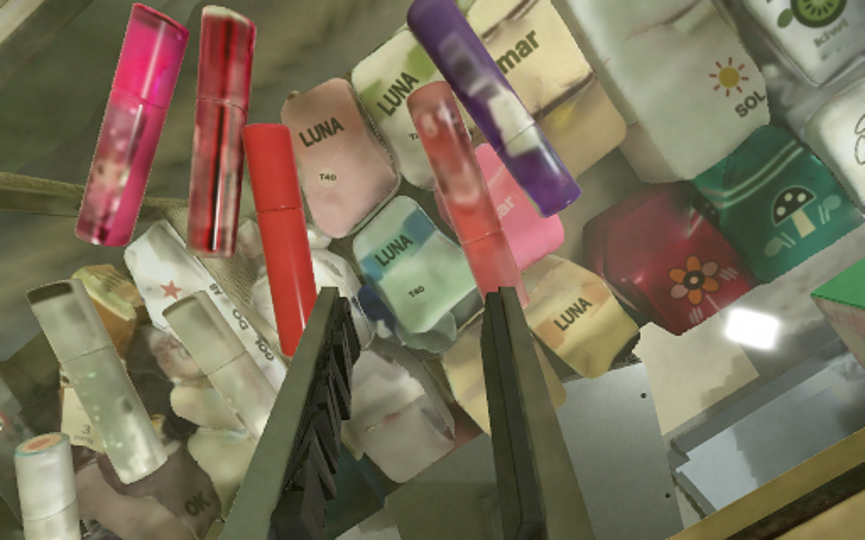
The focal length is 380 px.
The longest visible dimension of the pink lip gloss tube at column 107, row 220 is 0.05 meters.
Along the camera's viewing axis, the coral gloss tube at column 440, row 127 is 0.13 meters out.
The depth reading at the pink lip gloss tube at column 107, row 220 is 0.14 meters.
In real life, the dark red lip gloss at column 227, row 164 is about 0.05 meters long.
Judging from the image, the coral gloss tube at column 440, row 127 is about 0.06 meters long.
